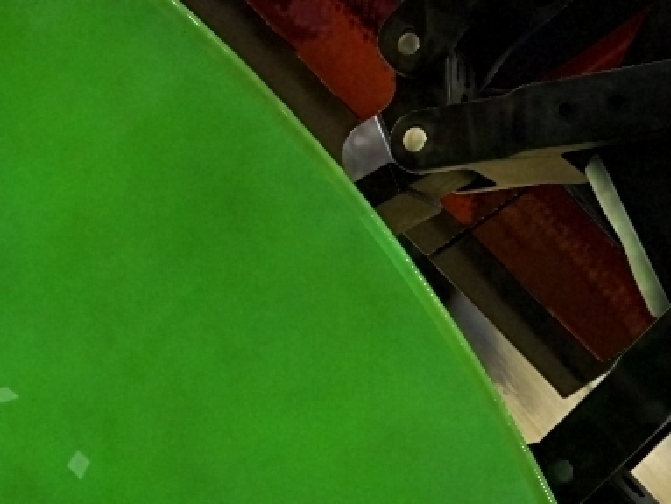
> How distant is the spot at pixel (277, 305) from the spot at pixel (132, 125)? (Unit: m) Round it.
I get 0.04 m.
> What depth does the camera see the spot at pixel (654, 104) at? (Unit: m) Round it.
The camera is 0.16 m from the spot at pixel (654, 104).
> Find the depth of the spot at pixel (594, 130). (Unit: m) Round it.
It's 0.16 m away.
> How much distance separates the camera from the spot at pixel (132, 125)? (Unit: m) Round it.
Around 0.15 m.
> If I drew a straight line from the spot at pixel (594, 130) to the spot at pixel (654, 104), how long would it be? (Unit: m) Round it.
Straight line: 0.01 m.
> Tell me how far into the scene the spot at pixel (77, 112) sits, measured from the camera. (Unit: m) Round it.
0.14 m, roughly.
